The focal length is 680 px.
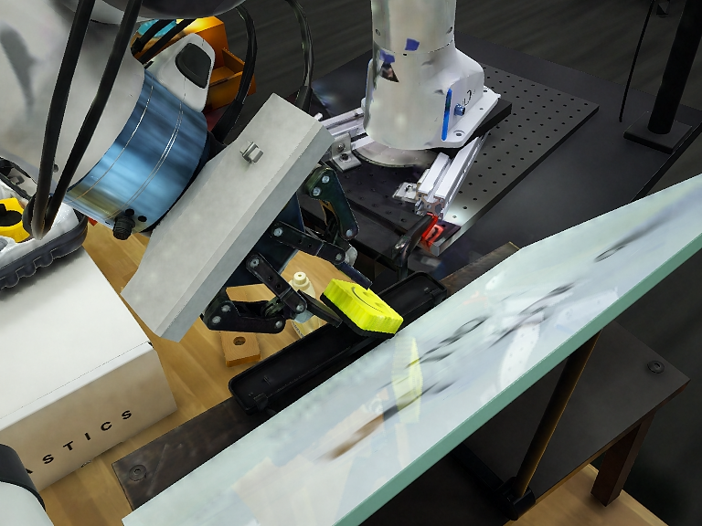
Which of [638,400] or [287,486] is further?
[638,400]

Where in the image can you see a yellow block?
(361, 318)

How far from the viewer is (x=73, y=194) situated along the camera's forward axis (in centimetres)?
35.8

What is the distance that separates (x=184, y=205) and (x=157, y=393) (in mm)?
415

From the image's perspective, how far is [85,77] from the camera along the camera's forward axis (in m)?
0.335

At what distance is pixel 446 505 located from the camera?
464 millimetres

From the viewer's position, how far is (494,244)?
93.6 cm

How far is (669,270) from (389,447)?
0.138 meters

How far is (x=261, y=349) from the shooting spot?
82.2 cm

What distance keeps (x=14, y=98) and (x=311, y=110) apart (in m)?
0.905

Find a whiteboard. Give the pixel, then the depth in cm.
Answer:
[358, 450], 27.8 cm

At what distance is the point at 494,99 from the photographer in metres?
1.057

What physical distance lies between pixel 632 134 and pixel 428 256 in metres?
0.425

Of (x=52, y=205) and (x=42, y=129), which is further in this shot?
(x=42, y=129)

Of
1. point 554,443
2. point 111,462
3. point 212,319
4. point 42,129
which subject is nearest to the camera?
point 42,129

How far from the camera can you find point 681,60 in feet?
3.270

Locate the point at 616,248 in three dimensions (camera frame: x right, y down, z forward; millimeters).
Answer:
(144, -8, 370)

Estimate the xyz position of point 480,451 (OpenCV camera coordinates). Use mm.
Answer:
(93, 136, 492)

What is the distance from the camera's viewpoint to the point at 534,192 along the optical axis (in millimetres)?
1013
